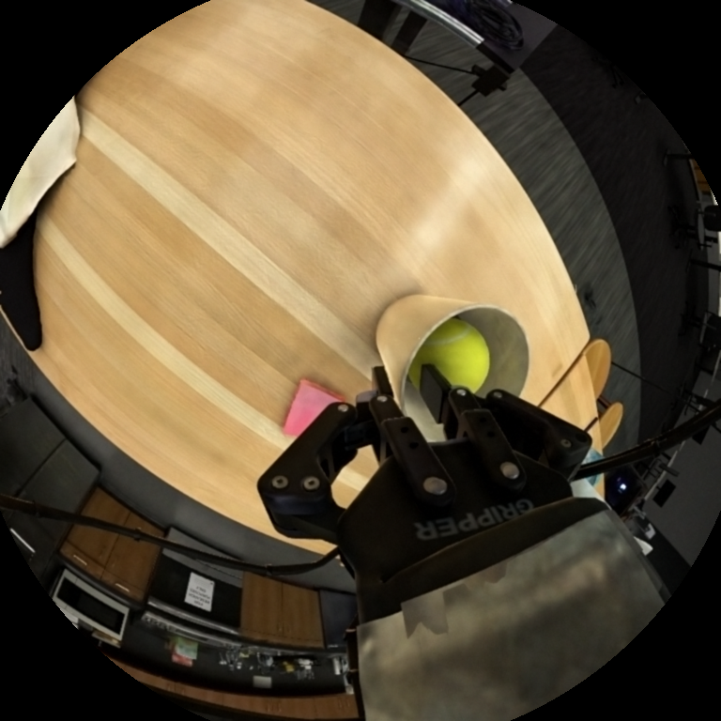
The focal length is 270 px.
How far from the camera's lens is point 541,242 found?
0.842ft

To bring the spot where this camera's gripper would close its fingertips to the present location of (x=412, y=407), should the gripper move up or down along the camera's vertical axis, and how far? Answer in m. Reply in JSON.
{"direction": "down", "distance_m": 0.025}

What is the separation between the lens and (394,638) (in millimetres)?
28

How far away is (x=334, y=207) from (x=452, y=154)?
138mm

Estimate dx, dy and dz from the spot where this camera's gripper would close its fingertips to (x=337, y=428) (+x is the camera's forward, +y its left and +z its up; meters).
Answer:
(-0.065, 0.036, -0.016)

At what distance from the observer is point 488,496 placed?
0.07 m

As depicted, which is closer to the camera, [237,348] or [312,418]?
[237,348]

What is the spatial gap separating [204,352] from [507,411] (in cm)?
26.1

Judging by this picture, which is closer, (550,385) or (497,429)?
(497,429)

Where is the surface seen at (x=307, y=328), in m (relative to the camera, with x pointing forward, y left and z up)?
(0.250, 0.050, 0.031)

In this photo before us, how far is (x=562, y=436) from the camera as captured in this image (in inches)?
3.38

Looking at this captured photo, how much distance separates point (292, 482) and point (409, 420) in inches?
1.91

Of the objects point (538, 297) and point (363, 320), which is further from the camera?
point (538, 297)

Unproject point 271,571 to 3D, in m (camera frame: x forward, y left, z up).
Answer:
(0.098, 0.043, -0.103)

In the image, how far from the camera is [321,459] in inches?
3.70

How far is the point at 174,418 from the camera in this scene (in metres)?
0.26

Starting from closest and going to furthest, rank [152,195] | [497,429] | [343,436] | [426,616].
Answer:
[426,616], [497,429], [343,436], [152,195]

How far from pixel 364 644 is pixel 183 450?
334 millimetres

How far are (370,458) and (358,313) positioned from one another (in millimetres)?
183

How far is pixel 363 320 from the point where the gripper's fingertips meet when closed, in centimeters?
10.3

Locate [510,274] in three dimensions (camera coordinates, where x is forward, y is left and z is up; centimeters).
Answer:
(26.5, -17.2, 9.9)

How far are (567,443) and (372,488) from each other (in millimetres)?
80

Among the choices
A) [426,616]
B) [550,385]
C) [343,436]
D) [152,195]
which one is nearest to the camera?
[426,616]

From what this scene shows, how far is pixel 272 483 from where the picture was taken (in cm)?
7.5

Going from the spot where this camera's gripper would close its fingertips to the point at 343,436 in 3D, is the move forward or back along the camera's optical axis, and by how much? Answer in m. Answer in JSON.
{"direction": "back", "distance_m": 0.055}

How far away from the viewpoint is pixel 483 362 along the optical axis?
6.65 inches

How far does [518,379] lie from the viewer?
17.4 centimetres
